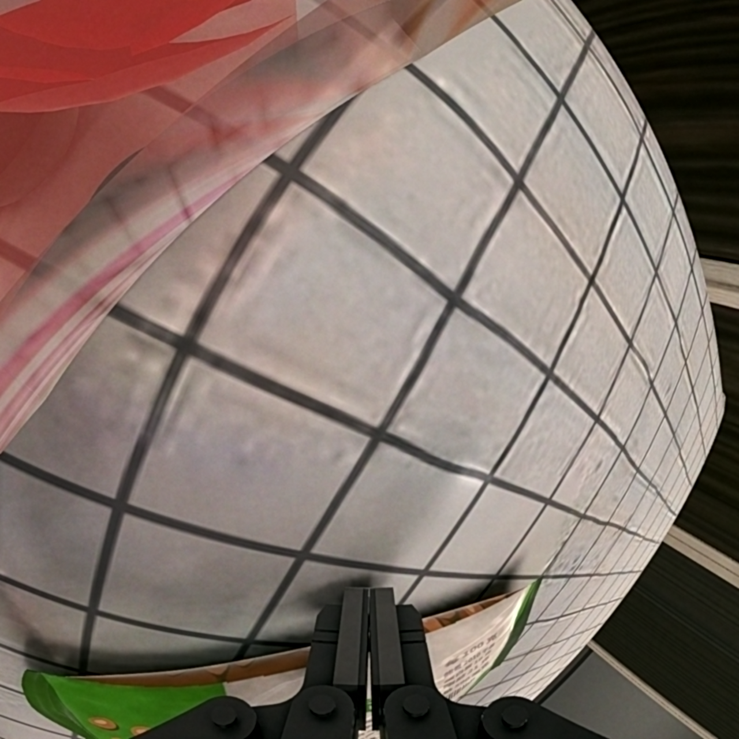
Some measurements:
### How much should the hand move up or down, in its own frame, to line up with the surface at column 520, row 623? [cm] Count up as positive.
-5.5

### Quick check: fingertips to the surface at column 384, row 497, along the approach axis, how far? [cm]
1.0

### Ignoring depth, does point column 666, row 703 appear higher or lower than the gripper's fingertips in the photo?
lower

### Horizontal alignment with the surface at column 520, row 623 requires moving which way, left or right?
right

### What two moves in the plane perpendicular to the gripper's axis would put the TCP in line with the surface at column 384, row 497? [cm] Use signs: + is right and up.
[0.4, 3.7]

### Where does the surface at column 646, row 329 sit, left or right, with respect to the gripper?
right

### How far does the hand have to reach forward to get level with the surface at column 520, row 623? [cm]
4.6

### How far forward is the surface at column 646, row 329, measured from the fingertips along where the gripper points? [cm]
6.2

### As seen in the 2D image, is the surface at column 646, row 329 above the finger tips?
yes

